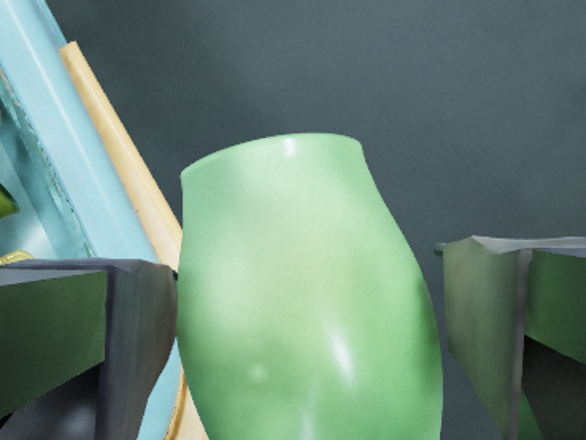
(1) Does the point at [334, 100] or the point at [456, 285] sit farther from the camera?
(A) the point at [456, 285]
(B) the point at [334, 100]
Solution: (B) the point at [334, 100]
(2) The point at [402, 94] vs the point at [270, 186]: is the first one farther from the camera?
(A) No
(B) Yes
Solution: (B) Yes
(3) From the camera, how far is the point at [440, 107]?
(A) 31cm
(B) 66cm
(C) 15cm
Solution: (A) 31cm
